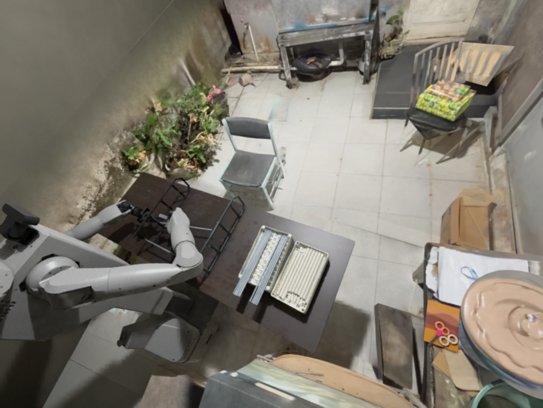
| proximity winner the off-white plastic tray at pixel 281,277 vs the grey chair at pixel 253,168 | the off-white plastic tray |
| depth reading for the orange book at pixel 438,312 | 1.30 meters |
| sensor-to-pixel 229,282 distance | 1.37 meters |
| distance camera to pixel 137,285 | 0.92 meters |
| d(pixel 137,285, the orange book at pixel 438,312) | 1.48 meters |
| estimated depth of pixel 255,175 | 2.15 meters |
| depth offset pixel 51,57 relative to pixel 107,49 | -0.36 meters |
